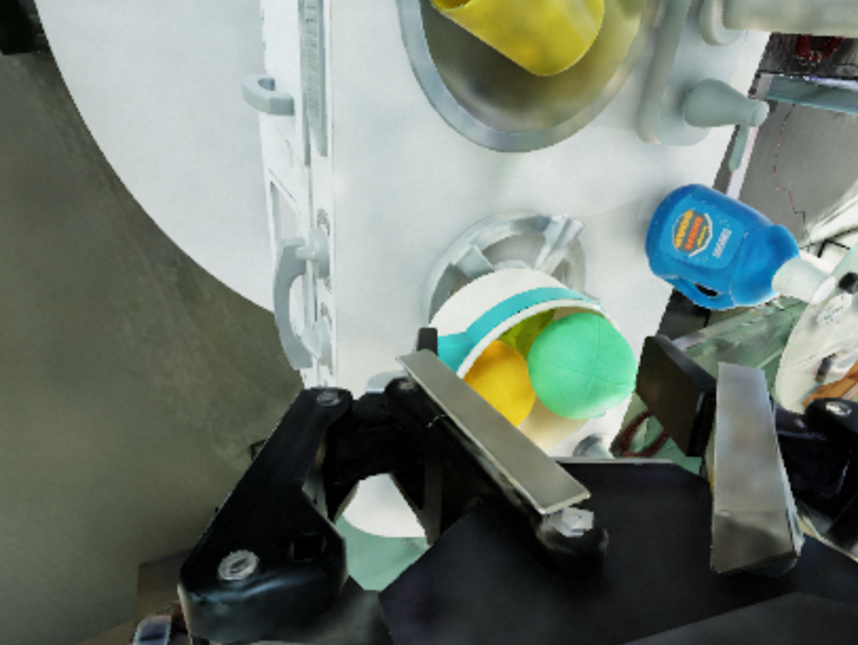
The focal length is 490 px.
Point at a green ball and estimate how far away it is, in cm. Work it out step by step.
Position in the image: (577, 356)
Edge pixels: (544, 330), (619, 404)
Size in the image = sqrt((619 - 544)**2 + (404 - 330)**2) = 105 px
True size ~ 5.9 cm
Depth = focal length * true size / size in the image = 490 * 5.9 / 105 = 27.5 cm
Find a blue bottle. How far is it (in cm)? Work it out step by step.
Position in the image: (732, 265)
Edge pixels: (653, 214), (771, 282)
Size in the image = sqrt((771 - 653)**2 + (282 - 214)**2) = 136 px
True size ~ 9.7 cm
Depth = focal length * true size / size in the image = 490 * 9.7 / 136 = 34.9 cm
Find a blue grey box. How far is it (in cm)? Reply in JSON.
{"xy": [146, 637], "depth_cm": 160.3}
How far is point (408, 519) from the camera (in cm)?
46.1
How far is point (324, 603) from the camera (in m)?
0.072
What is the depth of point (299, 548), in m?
0.077
